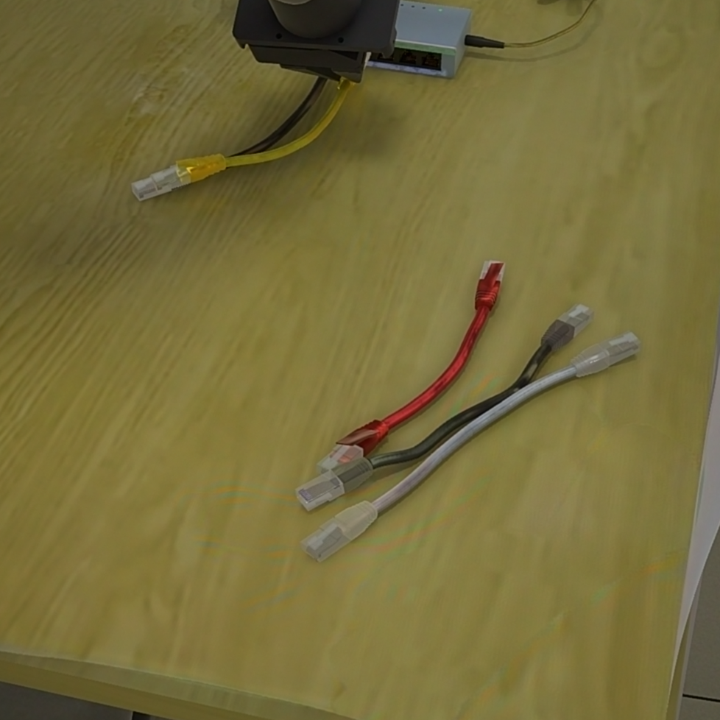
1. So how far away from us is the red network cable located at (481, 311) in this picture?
Around 95.9 centimeters.
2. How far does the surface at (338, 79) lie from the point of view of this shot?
Around 113.5 centimeters.
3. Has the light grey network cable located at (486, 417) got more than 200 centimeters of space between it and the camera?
no
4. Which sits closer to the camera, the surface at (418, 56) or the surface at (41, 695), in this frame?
The surface at (418, 56) is closer.
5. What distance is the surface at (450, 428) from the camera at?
That's 88.6 centimeters.
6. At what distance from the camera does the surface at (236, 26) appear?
Roughly 105.6 centimeters from the viewpoint.
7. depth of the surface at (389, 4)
103.9 centimeters from the camera.
